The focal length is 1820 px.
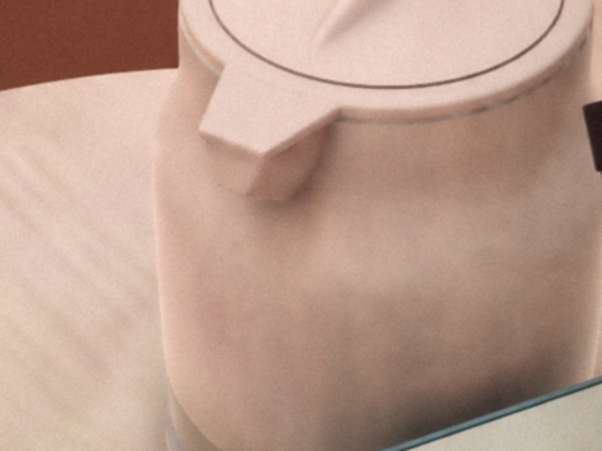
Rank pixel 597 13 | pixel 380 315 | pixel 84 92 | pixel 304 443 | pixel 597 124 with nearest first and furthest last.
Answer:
pixel 597 124 → pixel 380 315 → pixel 304 443 → pixel 84 92 → pixel 597 13

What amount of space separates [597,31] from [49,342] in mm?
1541

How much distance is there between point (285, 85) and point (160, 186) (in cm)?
7.4

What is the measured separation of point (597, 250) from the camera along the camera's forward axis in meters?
0.532

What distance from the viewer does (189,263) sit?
0.525 m

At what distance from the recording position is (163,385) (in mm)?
646

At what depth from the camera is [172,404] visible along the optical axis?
59.2 cm

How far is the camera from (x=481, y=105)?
472 millimetres

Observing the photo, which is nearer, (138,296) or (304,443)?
(304,443)

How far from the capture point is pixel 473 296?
0.500 meters

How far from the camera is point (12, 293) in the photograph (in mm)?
683

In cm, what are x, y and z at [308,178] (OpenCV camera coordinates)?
(0.2, -1.2, 48.4)

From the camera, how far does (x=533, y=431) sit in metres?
0.504

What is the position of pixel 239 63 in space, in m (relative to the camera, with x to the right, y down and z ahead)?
(-0.016, -0.043, 0.482)

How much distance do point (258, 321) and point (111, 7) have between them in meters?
1.440

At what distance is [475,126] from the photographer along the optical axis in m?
0.475

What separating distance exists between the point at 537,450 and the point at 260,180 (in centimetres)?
11.0

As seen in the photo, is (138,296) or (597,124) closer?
(597,124)

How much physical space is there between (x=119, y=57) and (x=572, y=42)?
1508 millimetres

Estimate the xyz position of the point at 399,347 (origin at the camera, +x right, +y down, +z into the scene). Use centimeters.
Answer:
(2.7, 3.4, 50.6)

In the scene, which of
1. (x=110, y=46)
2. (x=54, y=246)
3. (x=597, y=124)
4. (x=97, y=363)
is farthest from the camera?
(x=110, y=46)

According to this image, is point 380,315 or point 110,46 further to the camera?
point 110,46

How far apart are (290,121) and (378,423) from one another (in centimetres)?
10.7
